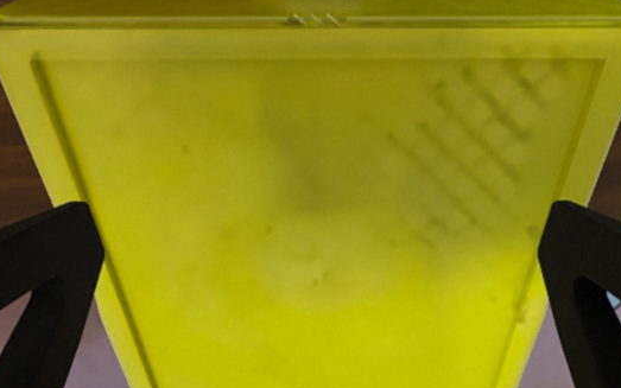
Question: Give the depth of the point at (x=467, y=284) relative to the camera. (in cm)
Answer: Around 18.8 cm.

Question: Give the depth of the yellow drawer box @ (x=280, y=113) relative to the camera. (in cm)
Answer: Around 14.7 cm.

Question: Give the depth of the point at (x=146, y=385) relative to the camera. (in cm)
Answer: Around 23.0 cm.

